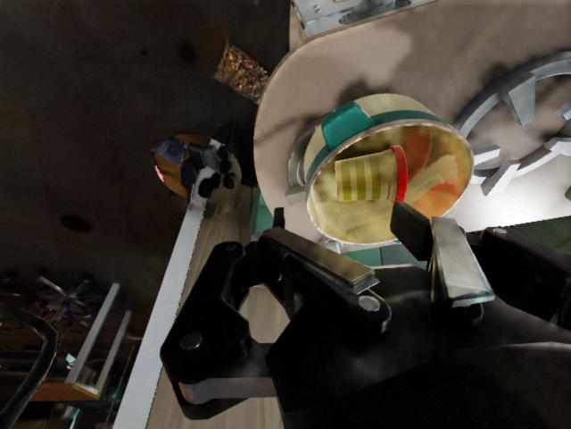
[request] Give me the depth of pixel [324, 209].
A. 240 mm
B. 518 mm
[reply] A.
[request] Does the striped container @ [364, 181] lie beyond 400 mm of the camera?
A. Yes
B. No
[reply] B.
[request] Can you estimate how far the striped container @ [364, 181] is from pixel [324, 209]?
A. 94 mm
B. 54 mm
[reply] B.
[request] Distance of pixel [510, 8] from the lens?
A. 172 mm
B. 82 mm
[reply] A.
